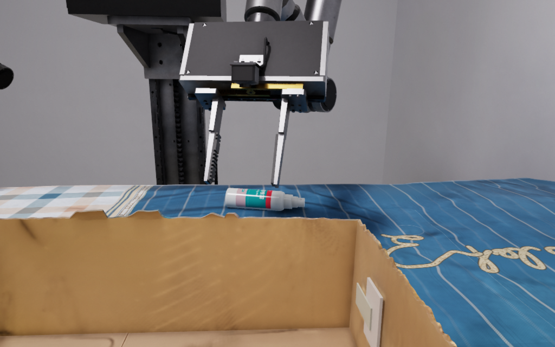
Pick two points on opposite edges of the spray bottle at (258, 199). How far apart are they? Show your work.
Physical size ≈ 9.9 cm
Edges: (225, 197), (283, 201)
Size in the image = √((283 - 225)² + (201 - 197)²) = 58 px
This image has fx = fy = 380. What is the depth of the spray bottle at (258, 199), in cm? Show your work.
Depth = focal length × physical size / size in the image = 380 × 9.9 / 58 = 64.9 cm
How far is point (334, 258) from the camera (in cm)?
32.8
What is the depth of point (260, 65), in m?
0.403
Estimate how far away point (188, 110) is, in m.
1.066
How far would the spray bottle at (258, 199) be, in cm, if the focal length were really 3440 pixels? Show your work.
Depth = focal length × physical size / size in the image = 3440 × 9.9 / 58 = 587.2 cm
